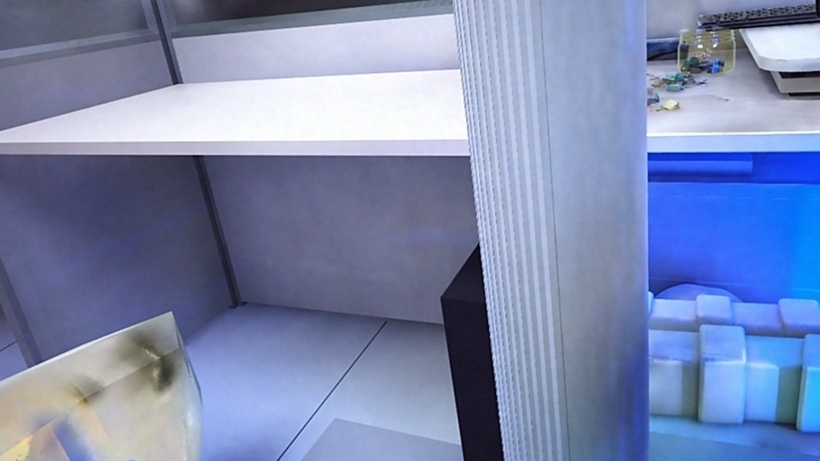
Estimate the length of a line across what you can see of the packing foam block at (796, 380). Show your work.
True span ≈ 10.0 cm
Edge pixels: (794, 423), (800, 338)
Apparent span = sqrt((800 - 794)^2 + (423 - 338)^2) = 85 px
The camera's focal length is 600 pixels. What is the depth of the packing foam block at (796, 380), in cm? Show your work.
Distance = focal length * true span / apparent span = 600 * 10.0 / 85 = 70.6 cm
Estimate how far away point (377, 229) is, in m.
1.691
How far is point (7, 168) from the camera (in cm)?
131.8
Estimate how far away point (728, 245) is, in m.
0.935
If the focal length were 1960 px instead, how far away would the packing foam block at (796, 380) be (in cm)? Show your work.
Distance = focal length * true span / apparent span = 1960 * 10.0 / 85 = 230.6 cm
